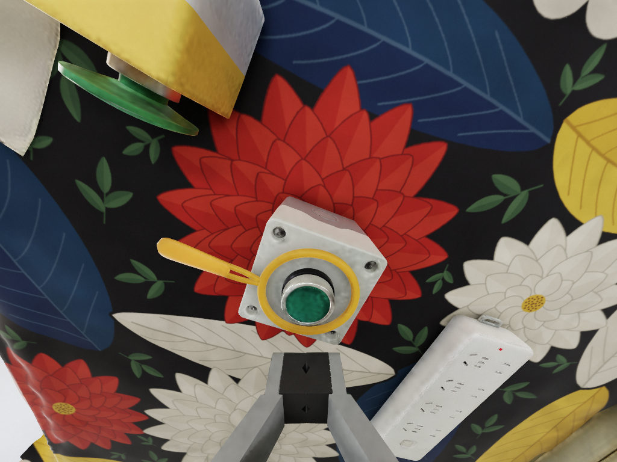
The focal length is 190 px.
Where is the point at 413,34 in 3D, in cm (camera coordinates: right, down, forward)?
(7.1, -13.3, 12.7)

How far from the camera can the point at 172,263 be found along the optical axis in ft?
0.623

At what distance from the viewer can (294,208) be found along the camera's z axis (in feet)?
0.421

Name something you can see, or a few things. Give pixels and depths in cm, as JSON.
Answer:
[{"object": "white power strip", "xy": [487, 346], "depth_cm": 18.4}]

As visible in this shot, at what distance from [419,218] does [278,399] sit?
16.9 centimetres

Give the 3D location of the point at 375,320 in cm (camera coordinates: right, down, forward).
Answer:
(7.5, 10.1, 21.1)

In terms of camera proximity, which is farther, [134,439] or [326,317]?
[134,439]

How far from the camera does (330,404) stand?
0.065 metres

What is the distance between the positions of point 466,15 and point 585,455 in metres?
0.562

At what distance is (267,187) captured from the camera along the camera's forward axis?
16.3 cm

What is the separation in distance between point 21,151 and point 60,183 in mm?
30

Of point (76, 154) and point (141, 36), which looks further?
point (76, 154)

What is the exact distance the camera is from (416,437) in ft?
0.781

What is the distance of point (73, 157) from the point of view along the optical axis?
15.7 cm

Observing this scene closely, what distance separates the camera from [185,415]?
10.92 inches

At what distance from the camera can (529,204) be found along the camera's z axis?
165 millimetres

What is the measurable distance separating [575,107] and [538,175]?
0.159 feet

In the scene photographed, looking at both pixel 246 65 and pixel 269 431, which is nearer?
pixel 269 431
